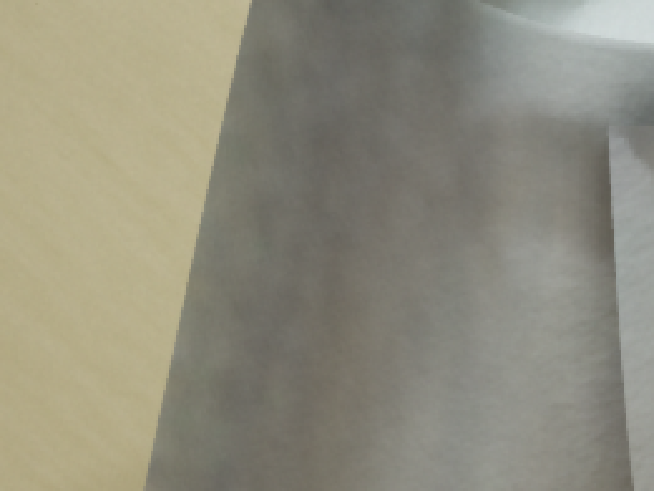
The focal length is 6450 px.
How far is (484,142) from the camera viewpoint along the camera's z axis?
1342 millimetres

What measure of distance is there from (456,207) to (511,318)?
30 mm

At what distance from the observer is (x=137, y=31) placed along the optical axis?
5.825 ft

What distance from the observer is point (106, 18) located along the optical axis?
177.7 centimetres

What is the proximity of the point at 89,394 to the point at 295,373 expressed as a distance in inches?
10.09

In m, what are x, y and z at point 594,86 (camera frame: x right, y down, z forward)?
(0.055, -0.033, 1.328)

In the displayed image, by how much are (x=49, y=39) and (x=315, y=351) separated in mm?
386

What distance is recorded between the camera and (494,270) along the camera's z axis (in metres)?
1.36

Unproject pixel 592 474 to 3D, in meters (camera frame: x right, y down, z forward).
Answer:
(0.058, 0.050, 1.399)

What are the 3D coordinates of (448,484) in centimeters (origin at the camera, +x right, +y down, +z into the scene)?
(2.6, 5.2, 139.8)

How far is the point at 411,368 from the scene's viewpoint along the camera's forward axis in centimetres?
138.2

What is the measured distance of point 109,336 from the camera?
1.67 metres

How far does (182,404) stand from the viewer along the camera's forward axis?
56.99 inches

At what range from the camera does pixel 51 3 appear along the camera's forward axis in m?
1.78

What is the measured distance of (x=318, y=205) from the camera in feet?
4.51

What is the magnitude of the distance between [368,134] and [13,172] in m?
0.37
